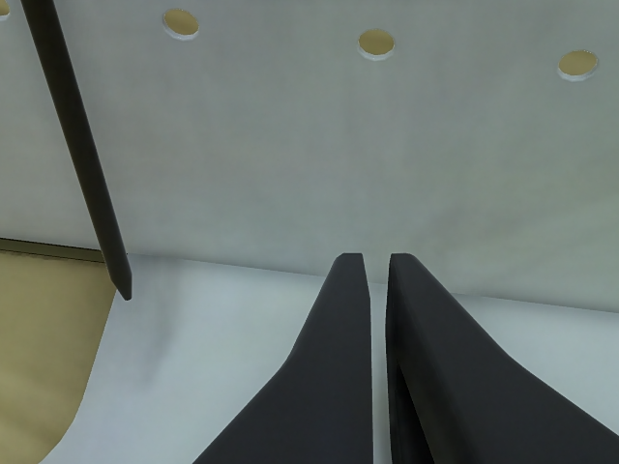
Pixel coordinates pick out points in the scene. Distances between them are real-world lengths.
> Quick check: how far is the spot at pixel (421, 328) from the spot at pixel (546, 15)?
0.043 m
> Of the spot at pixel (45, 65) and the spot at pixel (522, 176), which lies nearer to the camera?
the spot at pixel (45, 65)
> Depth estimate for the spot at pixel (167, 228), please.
0.140 m
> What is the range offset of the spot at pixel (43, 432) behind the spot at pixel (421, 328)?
0.057 m
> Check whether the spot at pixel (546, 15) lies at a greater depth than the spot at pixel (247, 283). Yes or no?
no
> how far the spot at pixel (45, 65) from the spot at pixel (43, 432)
0.075 m
